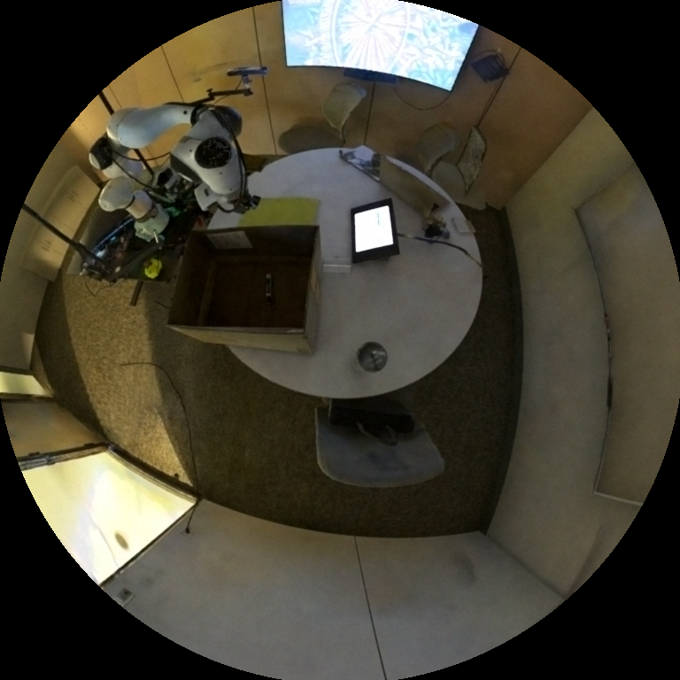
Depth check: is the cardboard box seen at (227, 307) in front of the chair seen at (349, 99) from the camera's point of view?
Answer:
Yep
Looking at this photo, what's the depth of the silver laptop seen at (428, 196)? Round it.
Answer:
Around 84 cm
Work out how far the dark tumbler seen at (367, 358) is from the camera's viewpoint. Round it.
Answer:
Around 64 cm
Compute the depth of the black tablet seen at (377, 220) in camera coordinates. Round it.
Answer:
Around 90 cm
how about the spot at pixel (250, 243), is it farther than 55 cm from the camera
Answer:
Yep
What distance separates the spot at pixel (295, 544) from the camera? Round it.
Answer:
Around 114 cm
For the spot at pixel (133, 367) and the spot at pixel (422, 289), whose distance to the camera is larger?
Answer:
The spot at pixel (133, 367)
